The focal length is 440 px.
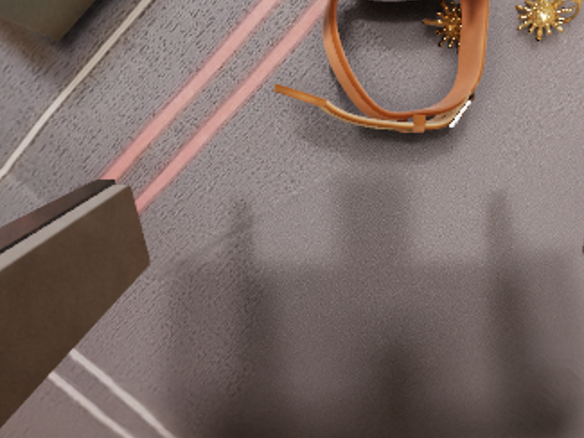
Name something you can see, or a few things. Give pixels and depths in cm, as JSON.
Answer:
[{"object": "spiky gold jewelry", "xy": [545, 15], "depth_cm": 14.5}]

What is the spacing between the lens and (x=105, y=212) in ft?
0.272

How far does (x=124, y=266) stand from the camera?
3.47 inches

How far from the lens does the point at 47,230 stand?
0.072 m

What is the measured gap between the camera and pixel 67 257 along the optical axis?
2.88 inches
